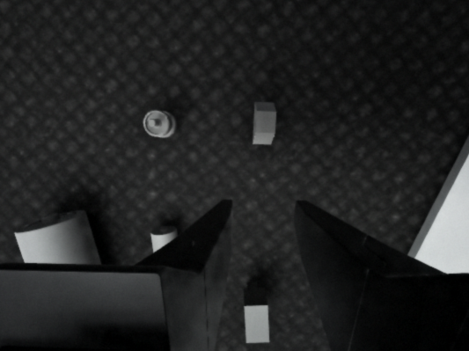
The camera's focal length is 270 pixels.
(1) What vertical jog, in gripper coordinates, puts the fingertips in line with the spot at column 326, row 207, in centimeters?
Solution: down: 2.0 cm
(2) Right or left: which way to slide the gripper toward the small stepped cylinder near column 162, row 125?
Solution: left
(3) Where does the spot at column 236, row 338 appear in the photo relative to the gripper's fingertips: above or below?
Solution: below
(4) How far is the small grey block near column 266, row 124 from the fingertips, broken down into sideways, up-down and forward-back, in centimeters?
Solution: right: 0.2 cm, up: 3.1 cm, forward: 2.7 cm
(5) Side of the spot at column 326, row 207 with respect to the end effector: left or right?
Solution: right
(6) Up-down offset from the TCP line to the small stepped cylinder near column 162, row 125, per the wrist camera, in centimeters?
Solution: up: 2.7 cm
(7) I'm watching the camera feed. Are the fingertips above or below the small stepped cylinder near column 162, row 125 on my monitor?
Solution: below
